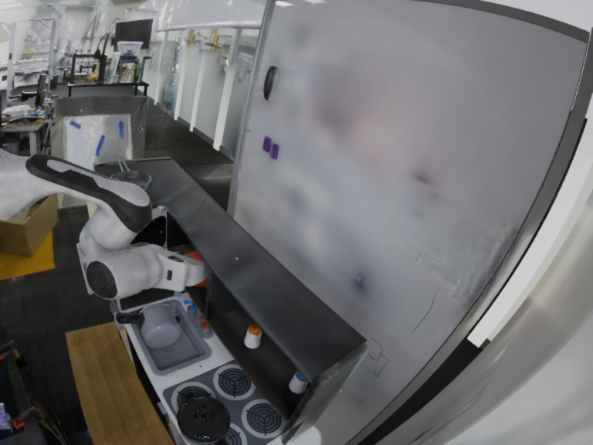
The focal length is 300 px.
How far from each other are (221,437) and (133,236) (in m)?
0.471

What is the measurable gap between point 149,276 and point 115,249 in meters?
0.084

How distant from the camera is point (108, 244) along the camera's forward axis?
472 millimetres

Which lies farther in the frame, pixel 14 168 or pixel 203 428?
pixel 203 428

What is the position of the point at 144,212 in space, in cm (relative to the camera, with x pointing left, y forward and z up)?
(26.9, 48.2, 1.8)

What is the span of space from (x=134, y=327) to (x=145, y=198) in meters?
0.499

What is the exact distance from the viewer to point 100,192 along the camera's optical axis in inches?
16.57

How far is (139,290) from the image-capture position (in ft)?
1.635

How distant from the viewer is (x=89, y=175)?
418 millimetres

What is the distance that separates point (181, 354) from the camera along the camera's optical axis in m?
0.822

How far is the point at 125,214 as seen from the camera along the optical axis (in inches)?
17.78

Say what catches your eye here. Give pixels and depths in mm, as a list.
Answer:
- white shaker [252, 336]: 587 mm
- pot [157, 321]: 768 mm

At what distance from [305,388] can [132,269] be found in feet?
1.320

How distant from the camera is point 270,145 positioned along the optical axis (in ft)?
3.327

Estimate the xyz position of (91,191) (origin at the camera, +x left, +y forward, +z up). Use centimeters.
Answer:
(33.4, 40.8, 5.1)

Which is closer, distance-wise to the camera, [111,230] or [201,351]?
[111,230]

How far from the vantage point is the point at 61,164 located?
1.248 ft

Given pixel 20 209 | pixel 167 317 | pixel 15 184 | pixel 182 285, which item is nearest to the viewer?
pixel 15 184
